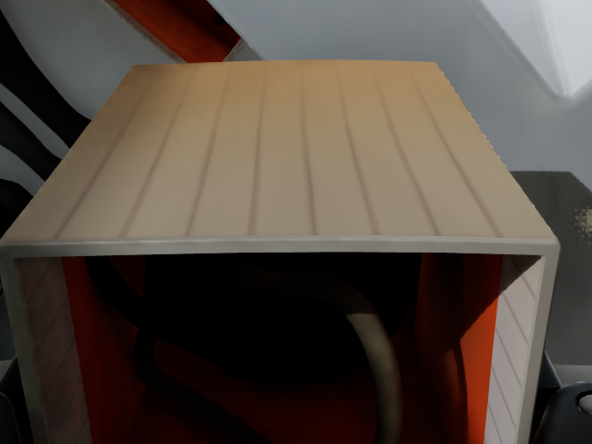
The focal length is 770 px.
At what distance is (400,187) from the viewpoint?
0.328 feet

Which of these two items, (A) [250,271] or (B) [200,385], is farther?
(B) [200,385]

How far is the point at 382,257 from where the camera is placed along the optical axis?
0.456ft

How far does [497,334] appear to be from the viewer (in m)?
0.11

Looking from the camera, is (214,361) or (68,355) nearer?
(68,355)

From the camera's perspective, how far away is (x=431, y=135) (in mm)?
118

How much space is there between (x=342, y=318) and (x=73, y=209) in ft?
0.22

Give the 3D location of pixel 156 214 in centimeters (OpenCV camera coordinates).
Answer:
(-1.7, -0.1, 9.2)

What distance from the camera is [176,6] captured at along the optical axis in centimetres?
44.7

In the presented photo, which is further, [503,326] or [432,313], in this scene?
[432,313]

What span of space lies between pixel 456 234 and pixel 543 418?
2.5 cm

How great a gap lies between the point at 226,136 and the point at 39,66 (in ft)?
1.27

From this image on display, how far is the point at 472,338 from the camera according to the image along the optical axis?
0.12 metres

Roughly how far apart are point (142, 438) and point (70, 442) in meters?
0.04

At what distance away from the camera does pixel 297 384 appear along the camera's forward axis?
156 mm

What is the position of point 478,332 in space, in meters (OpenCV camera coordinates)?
(0.028, 0.017, 0.119)

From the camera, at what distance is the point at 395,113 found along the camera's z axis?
12.8 centimetres
